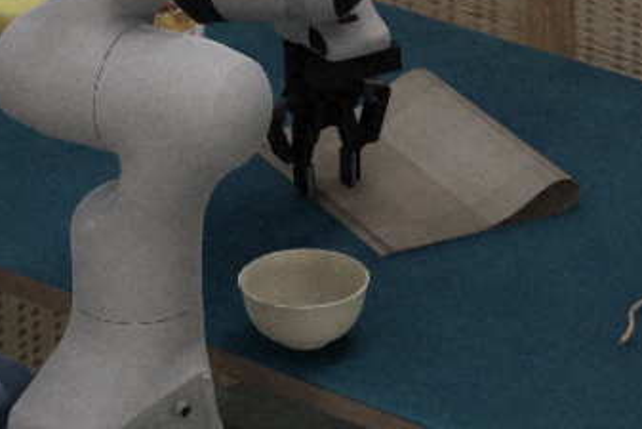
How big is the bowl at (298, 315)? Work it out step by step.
Real size: about 10.8 cm
Edge pixels: (243, 299), (363, 299)
Size in the image = 363 - 243 = 120 px
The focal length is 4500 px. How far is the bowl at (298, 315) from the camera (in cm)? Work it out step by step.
Depth = focal length * real size / size in the image = 4500 * 10.8 / 120 = 405.0 cm
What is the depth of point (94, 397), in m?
3.791
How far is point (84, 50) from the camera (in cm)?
373.1
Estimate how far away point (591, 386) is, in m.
4.001
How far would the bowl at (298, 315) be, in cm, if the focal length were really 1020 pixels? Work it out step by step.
Depth = focal length * real size / size in the image = 1020 * 10.8 / 120 = 91.8 cm
